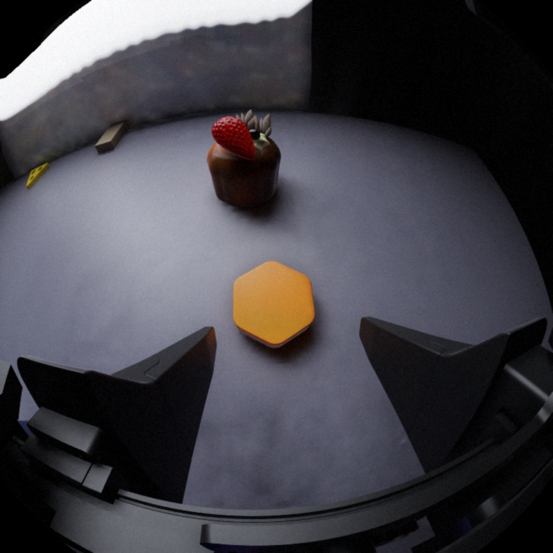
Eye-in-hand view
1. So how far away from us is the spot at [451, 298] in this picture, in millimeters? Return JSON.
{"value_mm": 158}
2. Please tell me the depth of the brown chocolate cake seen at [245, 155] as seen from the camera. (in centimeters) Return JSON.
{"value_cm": 13.6}
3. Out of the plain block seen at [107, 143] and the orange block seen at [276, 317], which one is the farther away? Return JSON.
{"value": "plain block"}
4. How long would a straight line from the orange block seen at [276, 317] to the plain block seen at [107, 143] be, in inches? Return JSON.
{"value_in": 11.9}
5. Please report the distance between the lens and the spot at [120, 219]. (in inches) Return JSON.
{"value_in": 6.9}
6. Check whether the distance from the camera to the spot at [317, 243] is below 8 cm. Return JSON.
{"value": false}
